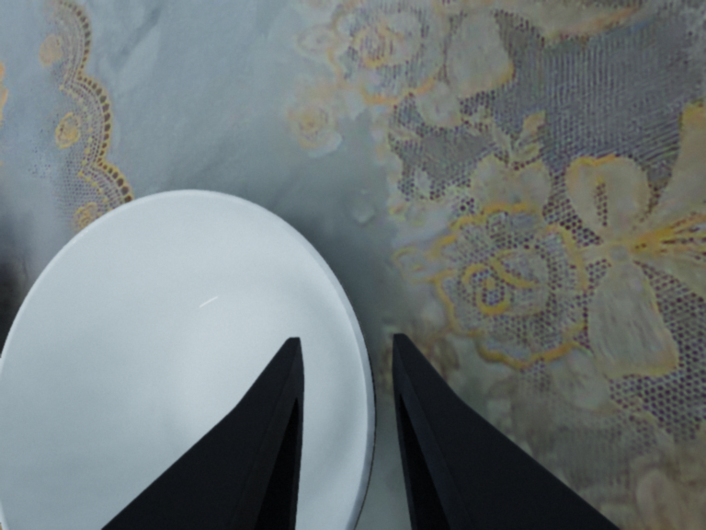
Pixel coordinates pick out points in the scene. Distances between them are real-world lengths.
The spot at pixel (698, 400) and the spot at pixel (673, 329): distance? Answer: Straight line: 24 mm.
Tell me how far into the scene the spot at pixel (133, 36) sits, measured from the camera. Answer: The spot at pixel (133, 36) sits about 245 mm away.
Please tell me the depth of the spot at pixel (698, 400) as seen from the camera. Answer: Around 141 mm.
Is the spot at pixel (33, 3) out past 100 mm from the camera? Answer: Yes
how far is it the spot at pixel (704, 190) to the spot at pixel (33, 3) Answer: Approximately 383 mm.
